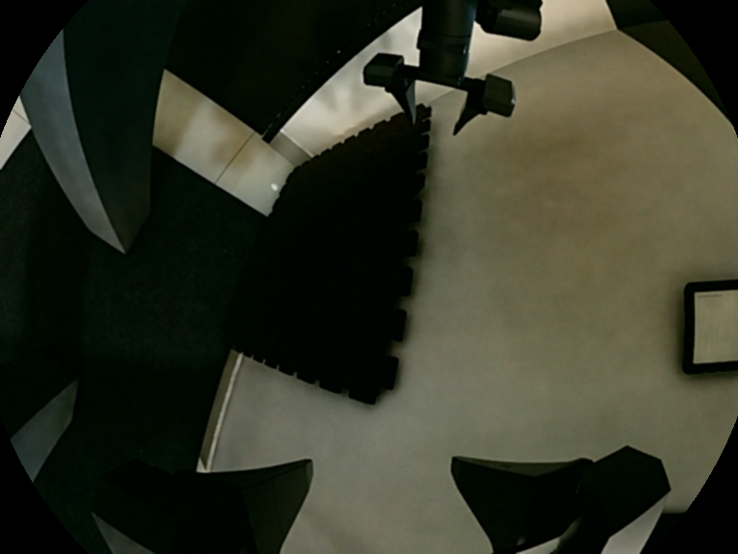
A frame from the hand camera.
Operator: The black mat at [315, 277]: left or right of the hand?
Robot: Left
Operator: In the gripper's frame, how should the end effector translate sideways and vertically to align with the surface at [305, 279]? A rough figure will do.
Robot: Left 13 cm, then up 15 cm
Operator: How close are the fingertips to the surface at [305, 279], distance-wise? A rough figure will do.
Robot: 41 cm
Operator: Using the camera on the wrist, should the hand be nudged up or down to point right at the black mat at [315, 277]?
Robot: Up
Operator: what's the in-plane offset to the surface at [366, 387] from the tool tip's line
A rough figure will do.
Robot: Left 1 cm, then up 0 cm
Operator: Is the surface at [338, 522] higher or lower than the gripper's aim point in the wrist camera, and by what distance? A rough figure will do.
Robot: Down 17 cm
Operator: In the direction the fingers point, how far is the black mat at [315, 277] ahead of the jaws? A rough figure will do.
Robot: 34 cm
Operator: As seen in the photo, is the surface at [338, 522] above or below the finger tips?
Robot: Below
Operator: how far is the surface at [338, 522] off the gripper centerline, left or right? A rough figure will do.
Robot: Left 4 cm
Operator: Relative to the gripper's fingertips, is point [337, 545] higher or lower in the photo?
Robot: Lower
